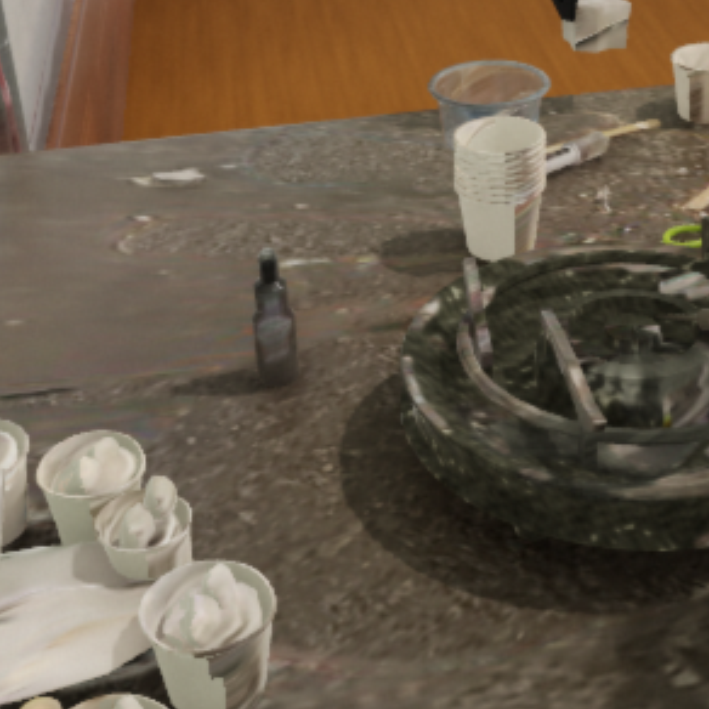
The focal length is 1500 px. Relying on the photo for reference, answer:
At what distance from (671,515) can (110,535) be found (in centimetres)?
26.6

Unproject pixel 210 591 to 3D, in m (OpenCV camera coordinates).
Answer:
(-0.063, 0.102, 0.666)

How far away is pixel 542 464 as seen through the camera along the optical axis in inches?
28.95

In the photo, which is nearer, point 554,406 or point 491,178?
point 554,406

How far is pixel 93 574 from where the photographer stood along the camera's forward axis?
72.0 centimetres

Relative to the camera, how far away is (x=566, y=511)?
2.372ft

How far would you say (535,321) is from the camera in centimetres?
85.8

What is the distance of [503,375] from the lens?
815 mm

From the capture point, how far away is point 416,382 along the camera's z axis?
2.595 feet

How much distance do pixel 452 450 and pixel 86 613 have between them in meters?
0.194

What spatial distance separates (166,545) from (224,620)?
0.193 ft

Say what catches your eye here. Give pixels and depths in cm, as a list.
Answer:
- large dark round container [489, 396]: 76.3 cm

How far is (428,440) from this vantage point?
783 millimetres

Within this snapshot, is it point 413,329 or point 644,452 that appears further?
point 413,329

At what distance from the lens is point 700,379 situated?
770 mm

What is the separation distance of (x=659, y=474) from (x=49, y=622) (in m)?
0.292

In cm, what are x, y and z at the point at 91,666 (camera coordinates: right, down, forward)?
(-11.5, 13.5, 66.8)

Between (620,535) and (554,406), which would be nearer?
(620,535)
